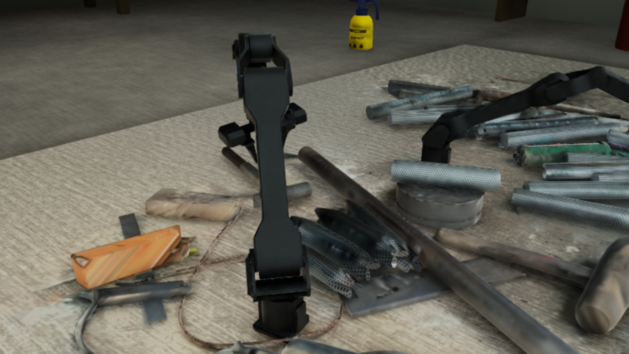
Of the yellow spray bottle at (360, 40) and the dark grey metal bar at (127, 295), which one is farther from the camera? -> the yellow spray bottle
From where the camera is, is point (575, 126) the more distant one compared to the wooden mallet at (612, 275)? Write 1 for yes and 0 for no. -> 1
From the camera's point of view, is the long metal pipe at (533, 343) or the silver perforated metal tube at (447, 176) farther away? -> the silver perforated metal tube
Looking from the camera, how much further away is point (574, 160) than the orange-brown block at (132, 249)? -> 392 millimetres
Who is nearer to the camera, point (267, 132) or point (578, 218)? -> point (267, 132)
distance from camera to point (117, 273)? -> 918 millimetres
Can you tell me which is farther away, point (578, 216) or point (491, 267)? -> point (578, 216)
